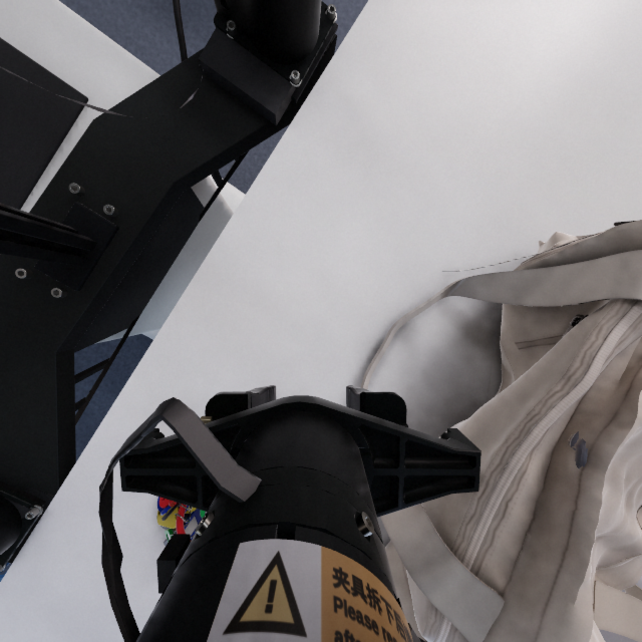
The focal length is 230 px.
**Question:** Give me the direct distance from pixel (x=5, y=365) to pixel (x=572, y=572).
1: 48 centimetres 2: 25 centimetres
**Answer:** 1

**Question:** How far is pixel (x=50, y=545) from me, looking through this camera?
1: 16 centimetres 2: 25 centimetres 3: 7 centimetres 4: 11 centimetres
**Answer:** 2

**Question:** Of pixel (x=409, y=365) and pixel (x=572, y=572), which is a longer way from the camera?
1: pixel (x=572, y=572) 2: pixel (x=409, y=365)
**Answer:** 2

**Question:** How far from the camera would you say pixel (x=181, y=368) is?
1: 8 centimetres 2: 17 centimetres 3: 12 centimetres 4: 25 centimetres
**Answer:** 4

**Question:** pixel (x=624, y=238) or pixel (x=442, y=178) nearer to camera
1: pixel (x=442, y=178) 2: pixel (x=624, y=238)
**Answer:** 2

